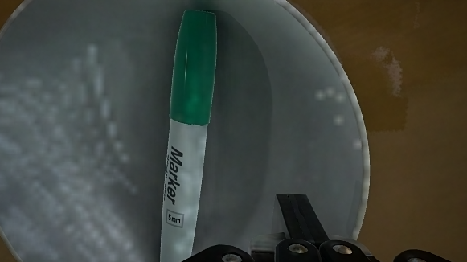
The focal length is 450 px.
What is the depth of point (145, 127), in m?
0.259
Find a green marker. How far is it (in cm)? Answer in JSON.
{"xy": [179, 172], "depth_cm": 22.5}
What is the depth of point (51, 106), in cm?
24.0
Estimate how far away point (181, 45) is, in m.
0.213
